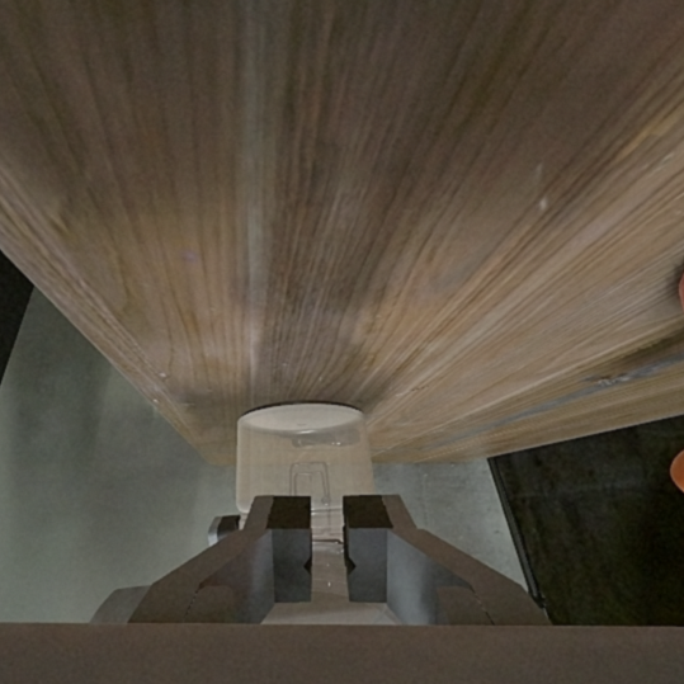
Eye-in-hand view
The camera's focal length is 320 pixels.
the spot at pixel (x=649, y=79) offset left or right of the gripper: right 0.090 m
the spot at pixel (x=665, y=249) offset left or right of the gripper: right 0.164 m
the spot at pixel (x=649, y=79) along-axis offset from the fingertips: 0.023 m
